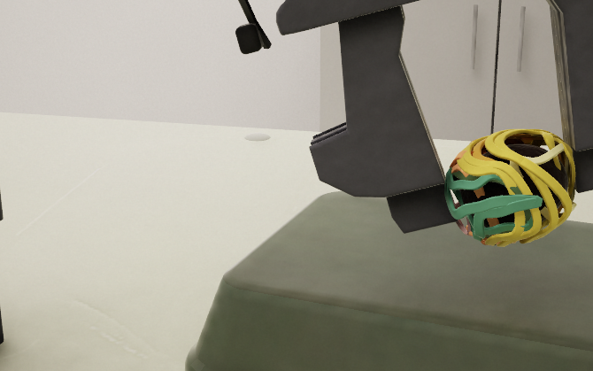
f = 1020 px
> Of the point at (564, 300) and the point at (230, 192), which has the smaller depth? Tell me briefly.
It's the point at (564, 300).
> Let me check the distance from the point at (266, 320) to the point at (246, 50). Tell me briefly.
0.071 meters or so.
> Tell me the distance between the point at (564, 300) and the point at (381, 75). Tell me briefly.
0.076 meters
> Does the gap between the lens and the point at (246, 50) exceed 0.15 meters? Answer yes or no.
Yes.
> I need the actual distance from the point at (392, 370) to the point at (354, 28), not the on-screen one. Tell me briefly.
About 0.087 meters.
